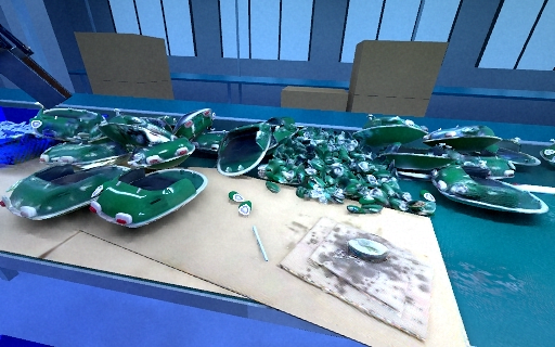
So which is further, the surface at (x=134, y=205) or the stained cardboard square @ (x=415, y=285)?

the surface at (x=134, y=205)

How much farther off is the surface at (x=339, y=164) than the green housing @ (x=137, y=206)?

173 millimeters

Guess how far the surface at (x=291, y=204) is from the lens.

424 millimeters

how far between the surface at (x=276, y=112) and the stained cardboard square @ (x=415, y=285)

1082 millimeters

